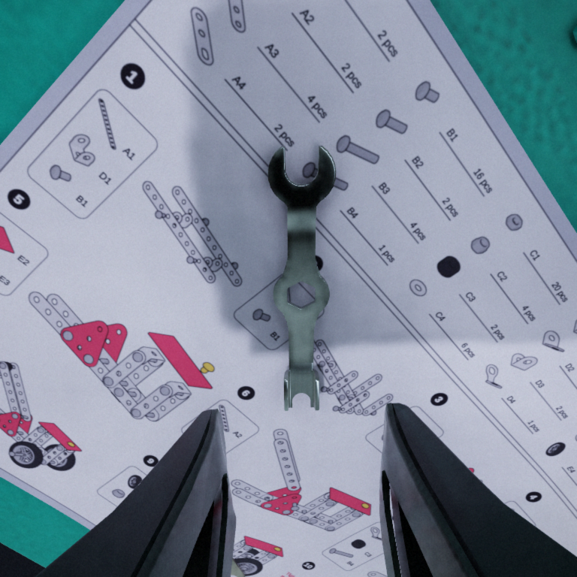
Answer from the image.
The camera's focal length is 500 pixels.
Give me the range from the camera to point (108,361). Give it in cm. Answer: I'd estimate 13.2 cm.
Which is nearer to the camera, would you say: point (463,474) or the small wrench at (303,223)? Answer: Looks like point (463,474).
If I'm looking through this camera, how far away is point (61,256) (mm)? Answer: It's about 117 mm away.
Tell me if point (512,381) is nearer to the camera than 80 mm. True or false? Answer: false
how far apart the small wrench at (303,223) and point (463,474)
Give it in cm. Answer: The distance is about 6.1 cm.
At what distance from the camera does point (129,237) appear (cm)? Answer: Roughly 11.4 cm from the viewpoint.
